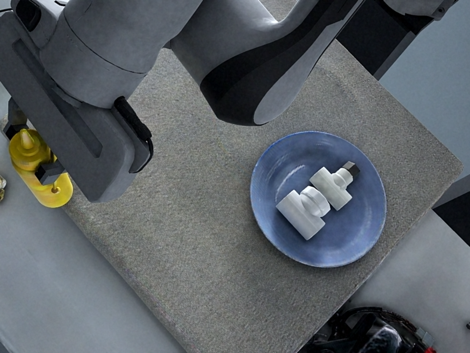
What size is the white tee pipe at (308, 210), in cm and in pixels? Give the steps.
True size ≈ 6.3 cm
Opposite edges: (291, 192), (322, 226)
Apparent size = sqrt((322 - 291)^2 + (226 - 192)^2) = 46 px
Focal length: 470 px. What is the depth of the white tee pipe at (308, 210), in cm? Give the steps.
Distance from the camera = focal length * true size / apparent size = 470 * 6.3 / 46 = 64.4 cm
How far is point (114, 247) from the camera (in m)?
0.624
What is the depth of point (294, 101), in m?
0.745
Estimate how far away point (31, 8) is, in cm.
41.0
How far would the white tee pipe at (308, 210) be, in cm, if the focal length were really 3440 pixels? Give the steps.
Distance from the camera = focal length * true size / apparent size = 3440 * 6.3 / 46 = 471.1 cm
